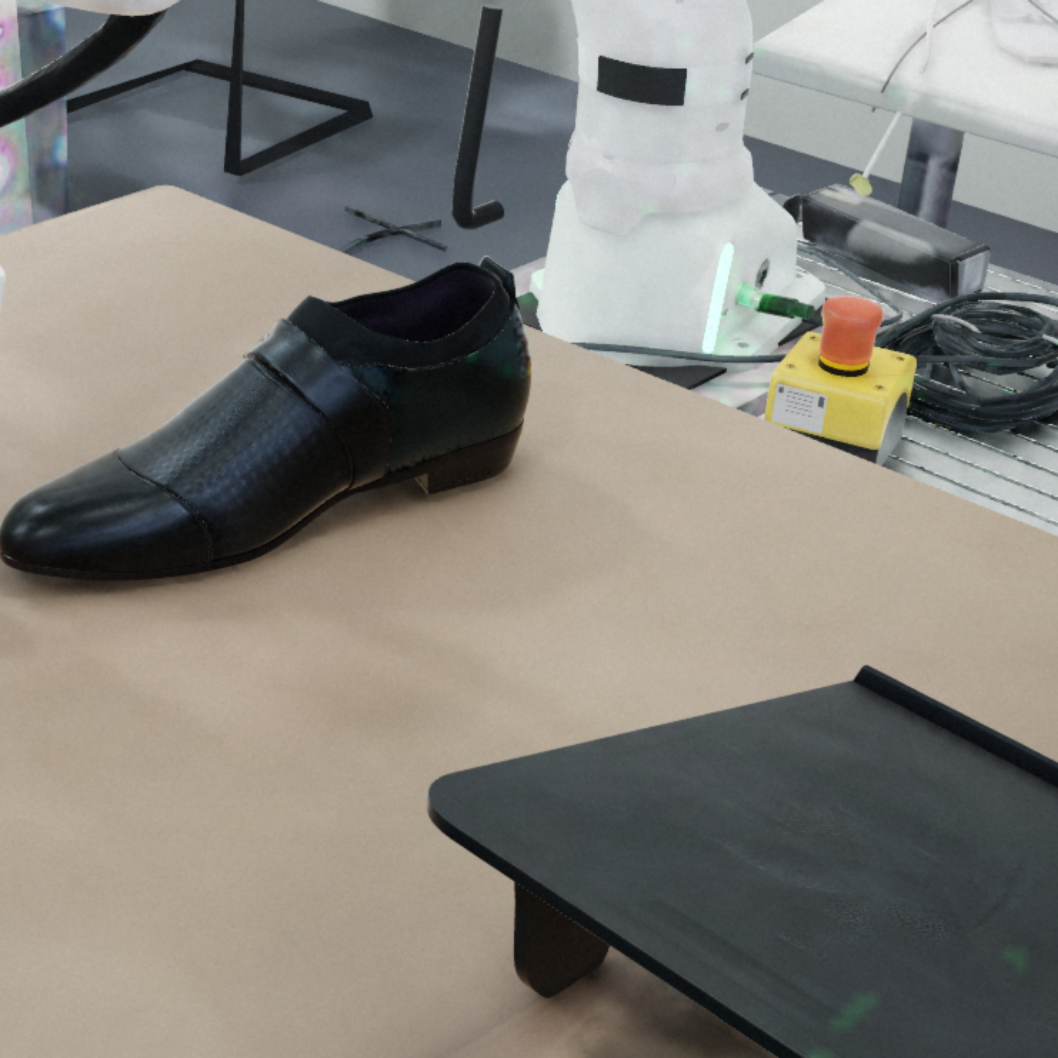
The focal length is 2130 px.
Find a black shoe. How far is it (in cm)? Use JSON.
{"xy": [203, 503], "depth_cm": 93.0}
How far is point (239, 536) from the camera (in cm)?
94.4
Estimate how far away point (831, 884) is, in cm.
61.6
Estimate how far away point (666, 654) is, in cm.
91.0
